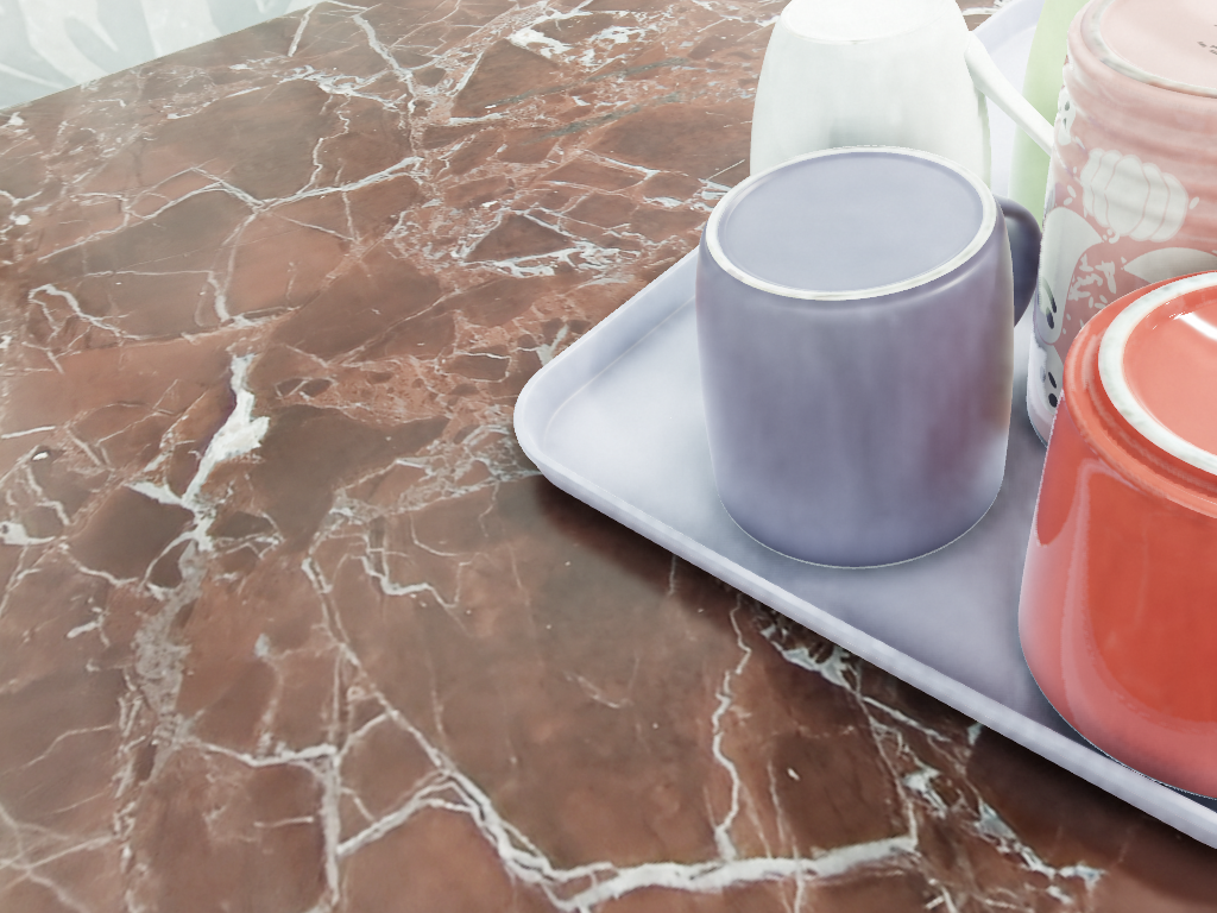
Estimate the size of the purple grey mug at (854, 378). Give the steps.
True size ~ 11.6 cm
Edges: (833, 567), (880, 146)
Size in the image = sqrt((880 - 833)**2 + (567 - 146)**2) = 424 px
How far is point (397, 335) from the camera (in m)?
0.443
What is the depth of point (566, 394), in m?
0.389
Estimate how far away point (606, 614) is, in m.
0.321
